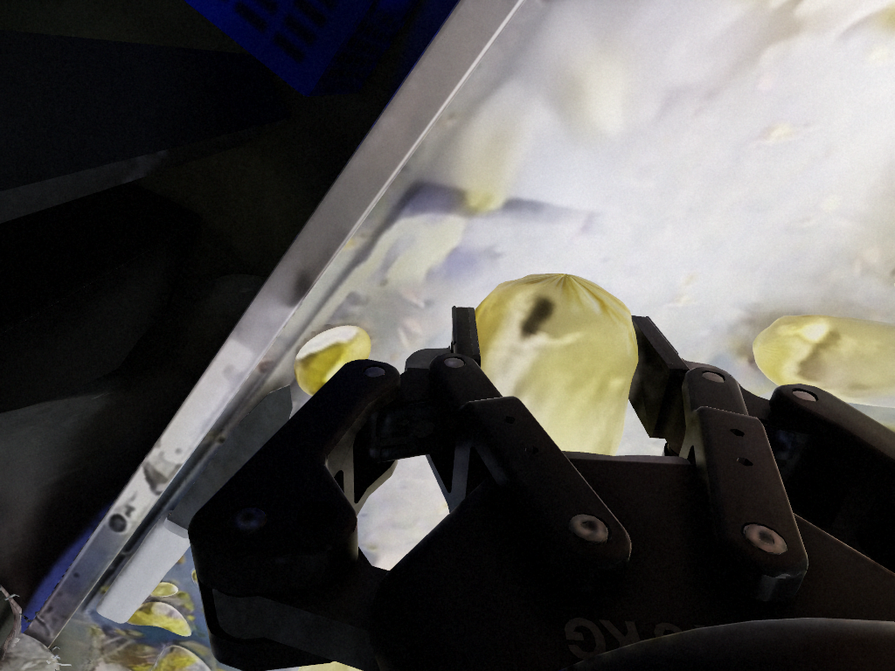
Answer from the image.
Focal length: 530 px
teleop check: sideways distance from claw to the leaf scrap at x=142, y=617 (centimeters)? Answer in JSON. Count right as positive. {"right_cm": -25.3}
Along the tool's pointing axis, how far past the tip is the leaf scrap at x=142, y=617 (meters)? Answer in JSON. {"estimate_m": 0.099}
